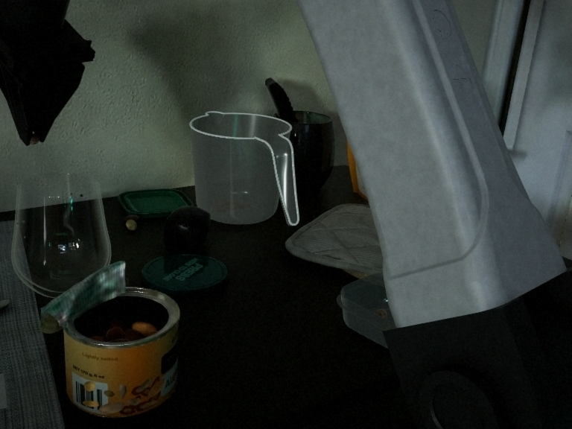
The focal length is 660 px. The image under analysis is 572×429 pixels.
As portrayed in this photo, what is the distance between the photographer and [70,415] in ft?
1.54

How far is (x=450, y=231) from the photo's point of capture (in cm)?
25.7

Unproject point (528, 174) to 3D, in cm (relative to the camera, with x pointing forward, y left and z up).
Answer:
(134.9, -49.9, 8.2)

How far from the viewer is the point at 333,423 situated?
0.54m

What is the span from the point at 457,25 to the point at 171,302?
31.5 cm

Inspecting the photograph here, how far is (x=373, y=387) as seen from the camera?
0.54 m

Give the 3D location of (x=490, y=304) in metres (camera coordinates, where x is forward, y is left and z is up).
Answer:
(0.246, -0.077, -0.034)

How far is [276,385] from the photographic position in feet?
1.71

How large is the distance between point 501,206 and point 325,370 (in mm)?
316

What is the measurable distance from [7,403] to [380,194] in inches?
13.36

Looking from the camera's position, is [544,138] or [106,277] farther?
[544,138]

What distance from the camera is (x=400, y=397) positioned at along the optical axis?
1.923 feet

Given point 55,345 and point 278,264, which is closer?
point 55,345

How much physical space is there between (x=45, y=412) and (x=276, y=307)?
24.3 centimetres

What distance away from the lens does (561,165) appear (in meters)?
1.31

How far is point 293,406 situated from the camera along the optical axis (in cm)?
49.7

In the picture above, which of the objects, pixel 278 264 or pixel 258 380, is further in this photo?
pixel 278 264
